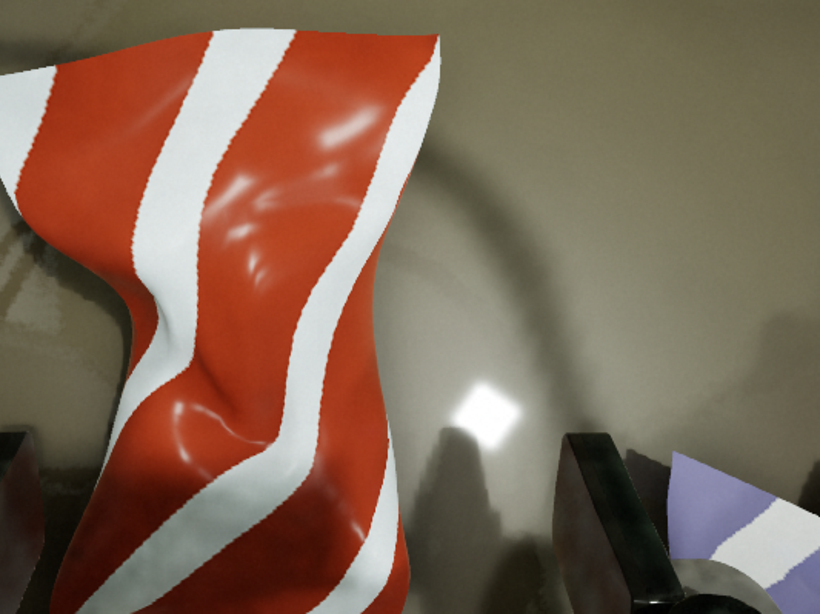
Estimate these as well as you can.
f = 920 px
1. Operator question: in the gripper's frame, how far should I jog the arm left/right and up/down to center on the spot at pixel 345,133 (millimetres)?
Move the gripper 8 millimetres right and 51 millimetres up.
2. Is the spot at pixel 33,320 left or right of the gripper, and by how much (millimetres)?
My estimate is 56 millimetres left.
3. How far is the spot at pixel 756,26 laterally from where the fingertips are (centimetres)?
Something like 9.9 centimetres right.
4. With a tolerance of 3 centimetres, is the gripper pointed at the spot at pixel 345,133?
No.
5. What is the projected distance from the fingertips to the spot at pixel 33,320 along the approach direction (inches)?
1.6 inches.
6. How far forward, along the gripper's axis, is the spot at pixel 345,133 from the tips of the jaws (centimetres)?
About 1.2 centimetres.
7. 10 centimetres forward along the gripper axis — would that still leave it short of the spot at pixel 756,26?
No.
